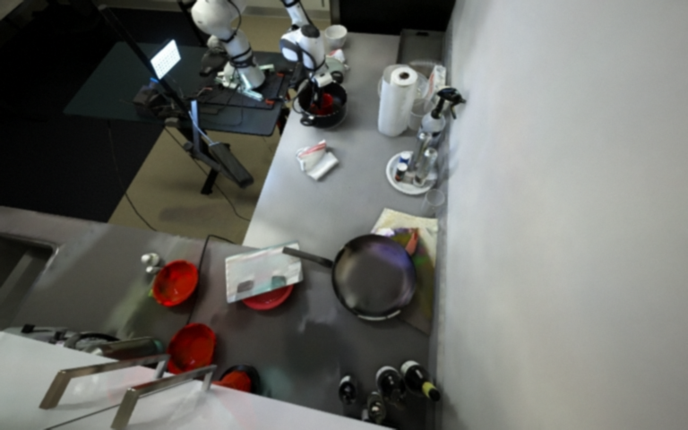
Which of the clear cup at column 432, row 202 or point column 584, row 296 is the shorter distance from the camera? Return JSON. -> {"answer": "point column 584, row 296"}
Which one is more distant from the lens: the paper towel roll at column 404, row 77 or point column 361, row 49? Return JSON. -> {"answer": "point column 361, row 49"}
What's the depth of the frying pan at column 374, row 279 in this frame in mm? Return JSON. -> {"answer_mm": 957}
